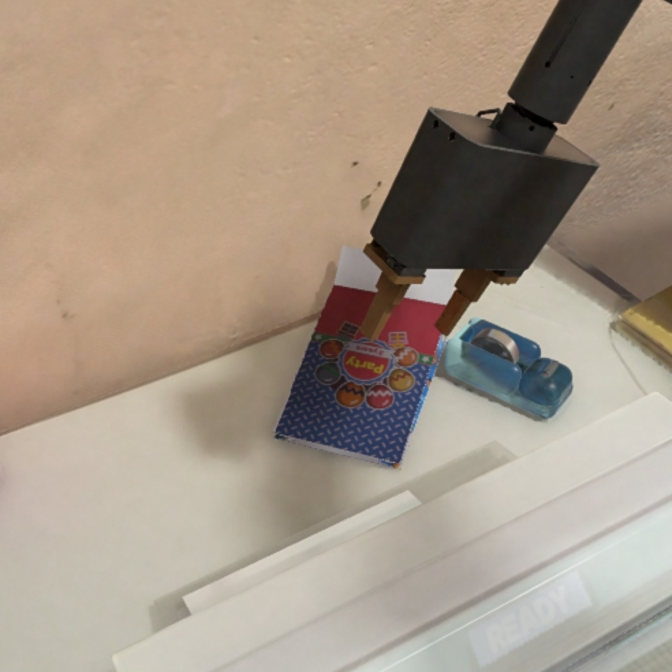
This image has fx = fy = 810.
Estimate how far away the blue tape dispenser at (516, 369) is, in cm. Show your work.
Physical span ~ 12.3 cm
Endpoints: (451, 338), (570, 395)
Apparent span = sqrt((570 - 451)**2 + (395 - 338)**2) = 132 px
Distance from the camera = focal length * physical span / apparent span = 810 * 12.3 / 132 = 75.5 cm
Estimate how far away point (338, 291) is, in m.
0.848
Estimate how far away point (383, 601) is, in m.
0.469
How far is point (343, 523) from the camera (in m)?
0.673
